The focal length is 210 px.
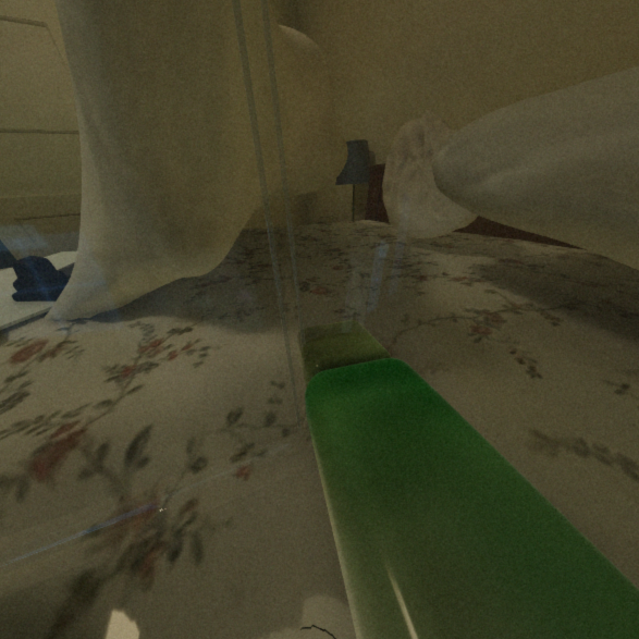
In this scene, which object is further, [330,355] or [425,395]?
[330,355]

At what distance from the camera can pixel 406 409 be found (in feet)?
0.232

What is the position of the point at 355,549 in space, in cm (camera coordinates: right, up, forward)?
(0.7, -5.4, 4.3)

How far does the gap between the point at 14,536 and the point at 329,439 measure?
0.528 feet

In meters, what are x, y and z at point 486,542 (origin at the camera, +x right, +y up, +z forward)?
(0.033, -0.049, 0.041)

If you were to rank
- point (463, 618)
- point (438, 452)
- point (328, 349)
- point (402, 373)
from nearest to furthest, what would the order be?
1. point (463, 618)
2. point (438, 452)
3. point (402, 373)
4. point (328, 349)

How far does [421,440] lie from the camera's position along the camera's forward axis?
0.199 ft

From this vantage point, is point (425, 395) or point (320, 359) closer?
point (425, 395)

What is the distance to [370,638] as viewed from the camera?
34 millimetres

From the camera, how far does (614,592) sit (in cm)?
3.6

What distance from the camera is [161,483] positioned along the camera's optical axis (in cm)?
10.2

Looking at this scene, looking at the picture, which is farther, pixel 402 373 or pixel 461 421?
pixel 402 373

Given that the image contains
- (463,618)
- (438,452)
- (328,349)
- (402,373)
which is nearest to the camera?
(463,618)

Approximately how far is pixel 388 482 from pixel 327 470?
0.018m

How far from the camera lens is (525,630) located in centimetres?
3.2

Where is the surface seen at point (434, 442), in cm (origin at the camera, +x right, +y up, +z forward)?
(3.3, -4.1, 6.0)

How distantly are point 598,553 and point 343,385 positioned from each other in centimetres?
6.3

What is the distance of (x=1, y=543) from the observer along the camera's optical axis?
82 mm

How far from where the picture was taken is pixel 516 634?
32 millimetres

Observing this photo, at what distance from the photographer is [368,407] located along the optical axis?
0.072 m

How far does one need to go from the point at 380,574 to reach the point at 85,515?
149mm
